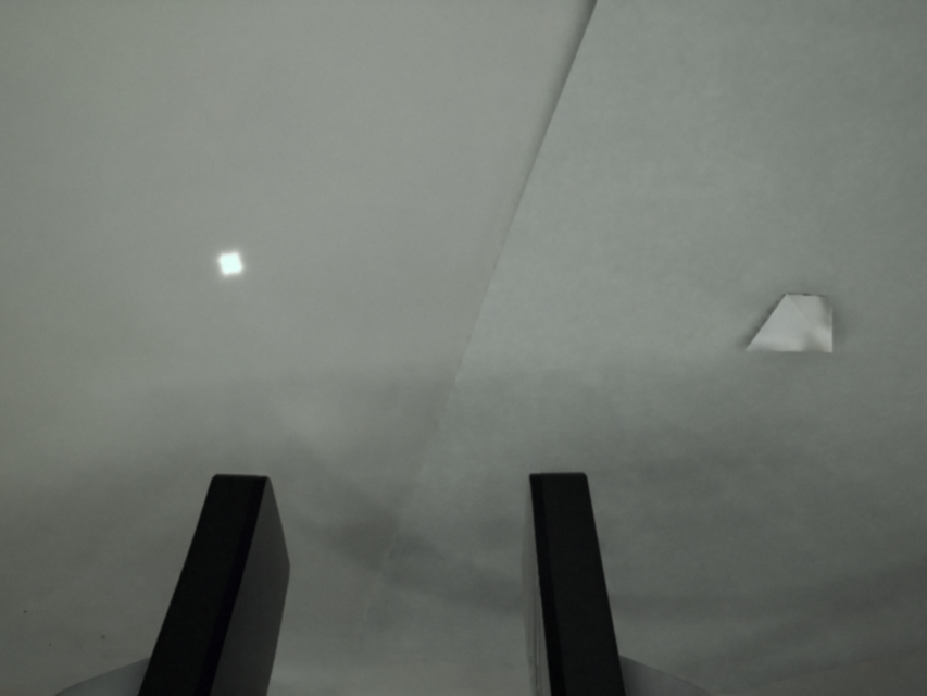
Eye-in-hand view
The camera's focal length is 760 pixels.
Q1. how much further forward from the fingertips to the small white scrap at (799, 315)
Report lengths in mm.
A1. Roughly 50 millimeters

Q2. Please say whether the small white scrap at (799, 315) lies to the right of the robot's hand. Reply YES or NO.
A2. YES

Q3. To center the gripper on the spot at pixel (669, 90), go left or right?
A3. Right

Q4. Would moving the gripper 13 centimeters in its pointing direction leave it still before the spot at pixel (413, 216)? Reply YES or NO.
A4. NO

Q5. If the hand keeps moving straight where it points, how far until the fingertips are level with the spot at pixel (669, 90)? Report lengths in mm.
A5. Roughly 52 millimeters

